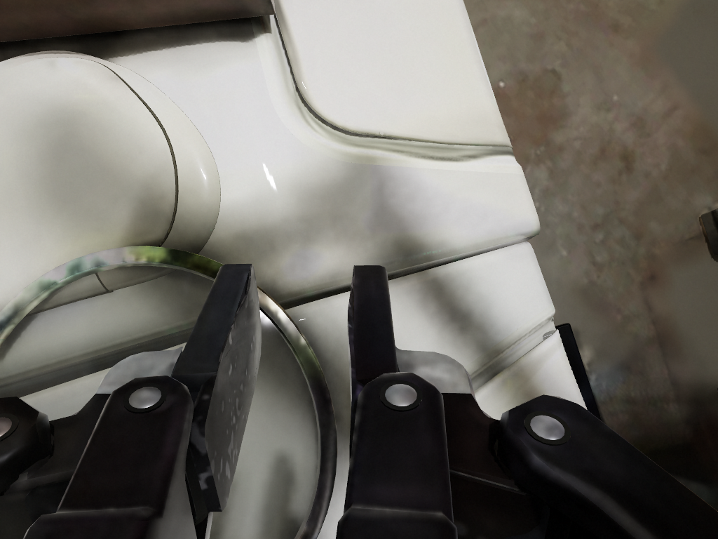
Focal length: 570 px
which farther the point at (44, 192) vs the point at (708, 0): The point at (708, 0).
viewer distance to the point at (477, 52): 38 centimeters.
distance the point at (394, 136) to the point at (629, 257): 98 centimeters.
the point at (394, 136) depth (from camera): 33 centimeters.
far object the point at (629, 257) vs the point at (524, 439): The point at (629, 257).
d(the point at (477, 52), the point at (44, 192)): 27 centimeters.
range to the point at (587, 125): 118 centimeters.
